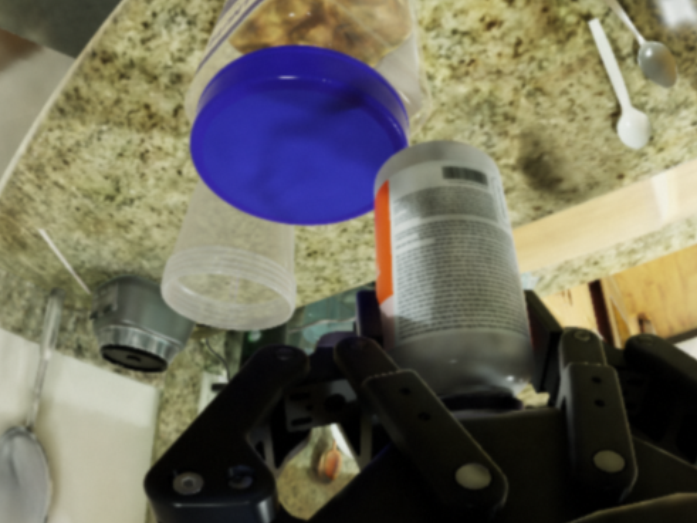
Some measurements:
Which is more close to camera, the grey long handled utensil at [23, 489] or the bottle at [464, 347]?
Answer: The bottle is closest.
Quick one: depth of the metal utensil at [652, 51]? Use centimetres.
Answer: It's about 34.3 cm away.
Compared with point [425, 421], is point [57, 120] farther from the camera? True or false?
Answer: true
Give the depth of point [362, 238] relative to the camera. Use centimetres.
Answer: I'd say 62.0 cm.
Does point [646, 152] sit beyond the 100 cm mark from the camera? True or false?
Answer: false
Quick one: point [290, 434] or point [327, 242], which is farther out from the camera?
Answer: That would be point [327, 242].
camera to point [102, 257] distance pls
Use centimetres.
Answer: It's roughly 68.6 cm from the lens.
